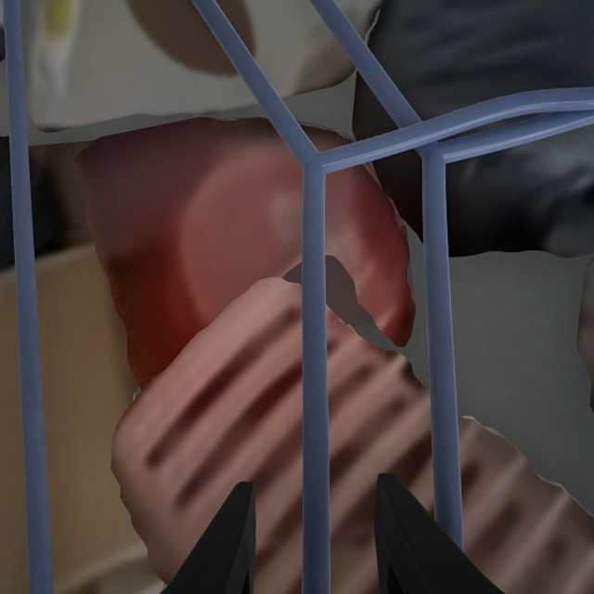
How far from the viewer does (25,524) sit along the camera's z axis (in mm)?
128

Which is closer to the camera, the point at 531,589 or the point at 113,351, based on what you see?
the point at 531,589

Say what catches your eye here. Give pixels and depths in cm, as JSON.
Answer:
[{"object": "blue hanger", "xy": [311, 209], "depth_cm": 12.8}]

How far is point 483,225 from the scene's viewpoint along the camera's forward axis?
0.142m

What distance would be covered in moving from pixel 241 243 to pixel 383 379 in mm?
54

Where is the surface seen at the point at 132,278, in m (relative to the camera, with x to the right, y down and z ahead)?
(-0.045, -0.005, 0.146)

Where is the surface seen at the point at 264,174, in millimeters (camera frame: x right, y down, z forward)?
(-9, -36, 157)

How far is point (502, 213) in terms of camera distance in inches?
5.72

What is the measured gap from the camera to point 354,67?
0.173m

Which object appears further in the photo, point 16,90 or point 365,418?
point 16,90

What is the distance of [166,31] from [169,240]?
0.074m

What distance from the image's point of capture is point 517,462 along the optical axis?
0.123 metres

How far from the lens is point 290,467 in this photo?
12.4cm

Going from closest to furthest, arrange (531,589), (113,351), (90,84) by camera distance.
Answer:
(531,589)
(113,351)
(90,84)

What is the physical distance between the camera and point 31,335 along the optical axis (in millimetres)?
132

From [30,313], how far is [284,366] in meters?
0.066

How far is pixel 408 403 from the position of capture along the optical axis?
0.129m

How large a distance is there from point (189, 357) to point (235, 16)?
115 millimetres
